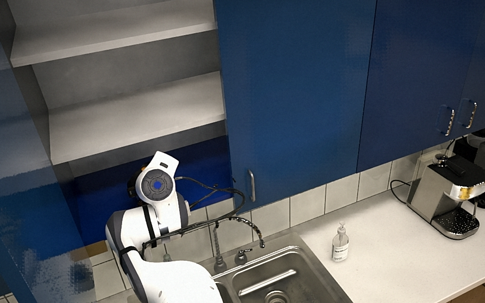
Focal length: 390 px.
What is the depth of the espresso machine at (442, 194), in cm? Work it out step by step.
True size ≈ 34.7 cm
Endpoints: (423, 219), (469, 161)
Size in the image = √((469 − 423)² + (219 − 161)²) = 74 px
Depth = focal length × true size / size in the image = 390 × 34.7 / 74 = 182.9 cm
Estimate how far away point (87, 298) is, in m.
0.869
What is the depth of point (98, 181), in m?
1.290
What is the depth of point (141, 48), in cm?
119.9
